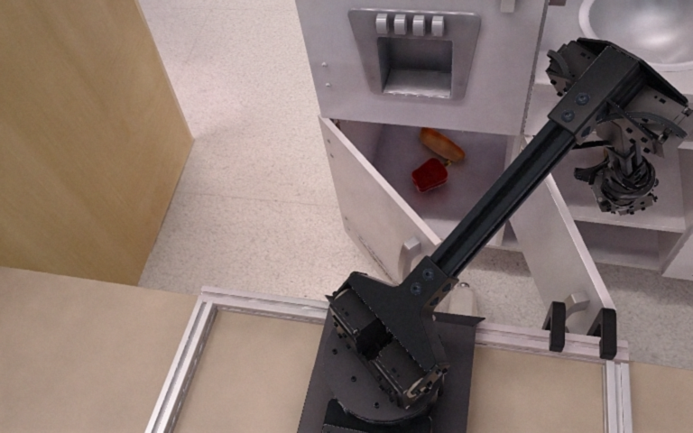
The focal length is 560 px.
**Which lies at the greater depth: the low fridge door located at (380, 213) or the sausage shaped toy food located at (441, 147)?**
Farther: the sausage shaped toy food

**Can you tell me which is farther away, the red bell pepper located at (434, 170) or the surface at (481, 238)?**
The red bell pepper located at (434, 170) is deeper.

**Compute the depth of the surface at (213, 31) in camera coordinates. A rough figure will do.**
Its depth is about 151 centimetres.

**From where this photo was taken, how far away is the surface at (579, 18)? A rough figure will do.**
I'd estimate 65 centimetres.

